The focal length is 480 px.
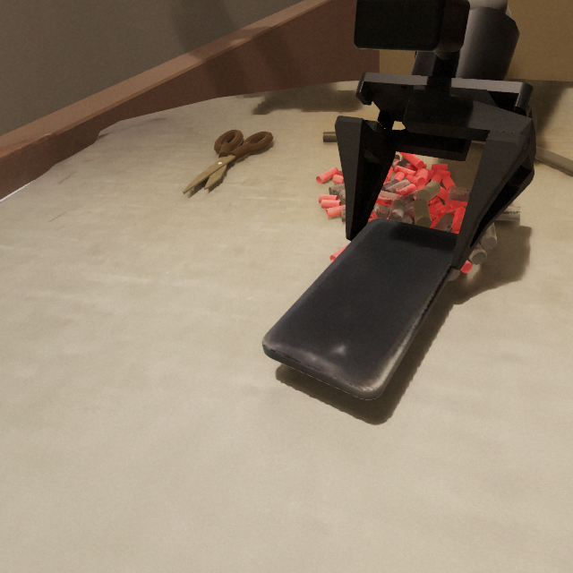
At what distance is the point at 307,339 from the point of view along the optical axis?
0.844ft

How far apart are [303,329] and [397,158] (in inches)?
11.41

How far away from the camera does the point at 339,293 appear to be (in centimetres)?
28.3

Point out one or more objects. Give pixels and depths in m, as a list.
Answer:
- long grey tube (557, 161): 0.436 m
- black smartphone (314, 334): 0.260 m

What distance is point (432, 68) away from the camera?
0.281 metres

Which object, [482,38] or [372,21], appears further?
[482,38]

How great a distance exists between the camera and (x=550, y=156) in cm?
44.4

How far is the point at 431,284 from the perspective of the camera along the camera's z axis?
279 millimetres

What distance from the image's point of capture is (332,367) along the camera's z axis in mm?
240

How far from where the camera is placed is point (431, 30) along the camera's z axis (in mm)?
205

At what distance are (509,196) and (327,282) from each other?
4.94 inches

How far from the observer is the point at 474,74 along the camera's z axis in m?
0.274

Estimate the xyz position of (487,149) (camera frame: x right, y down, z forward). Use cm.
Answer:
(10.9, -7.4, 25.8)

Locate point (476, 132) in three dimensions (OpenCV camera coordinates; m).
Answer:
(0.106, -0.086, 0.266)

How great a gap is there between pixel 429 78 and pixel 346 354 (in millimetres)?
168

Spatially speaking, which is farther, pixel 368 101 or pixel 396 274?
pixel 368 101

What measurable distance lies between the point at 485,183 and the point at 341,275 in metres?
0.097

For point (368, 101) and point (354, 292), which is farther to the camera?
point (368, 101)
